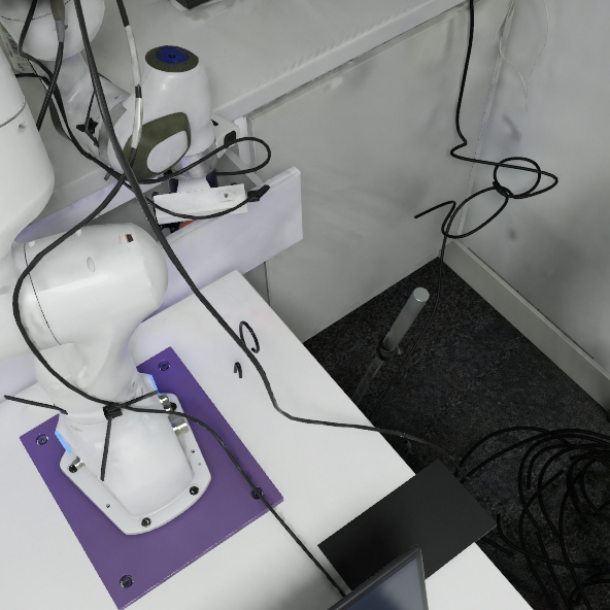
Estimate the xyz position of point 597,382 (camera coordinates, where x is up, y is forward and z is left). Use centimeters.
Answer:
(-19.4, 184.5, -72.1)

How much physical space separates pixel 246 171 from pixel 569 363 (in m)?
1.126

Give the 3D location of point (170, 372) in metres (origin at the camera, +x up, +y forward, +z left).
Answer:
(-0.101, 1.109, 0.199)

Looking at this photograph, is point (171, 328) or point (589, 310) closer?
point (171, 328)

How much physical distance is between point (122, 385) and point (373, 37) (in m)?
0.763

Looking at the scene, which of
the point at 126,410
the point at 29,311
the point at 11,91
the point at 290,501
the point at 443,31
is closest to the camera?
the point at 11,91

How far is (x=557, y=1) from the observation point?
142.6cm

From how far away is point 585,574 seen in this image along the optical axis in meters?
1.630

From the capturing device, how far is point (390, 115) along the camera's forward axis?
1.493m

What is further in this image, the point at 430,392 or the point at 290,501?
the point at 430,392

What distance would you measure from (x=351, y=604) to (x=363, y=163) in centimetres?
101.9

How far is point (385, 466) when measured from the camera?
1.024 m

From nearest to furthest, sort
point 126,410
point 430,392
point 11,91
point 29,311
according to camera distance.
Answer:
point 11,91 → point 29,311 → point 126,410 → point 430,392

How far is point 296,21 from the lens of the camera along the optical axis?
1317 millimetres

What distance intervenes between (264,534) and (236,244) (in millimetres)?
468

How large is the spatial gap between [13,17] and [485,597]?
0.842 m

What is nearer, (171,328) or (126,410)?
(126,410)

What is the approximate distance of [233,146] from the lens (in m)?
1.331

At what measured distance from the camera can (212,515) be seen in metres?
0.977

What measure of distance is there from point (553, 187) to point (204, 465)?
1014 mm

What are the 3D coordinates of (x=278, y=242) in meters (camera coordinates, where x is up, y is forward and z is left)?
(0.103, 1.281, 0.044)

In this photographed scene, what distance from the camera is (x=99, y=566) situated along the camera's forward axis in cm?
94.3

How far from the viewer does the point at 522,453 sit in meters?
1.806
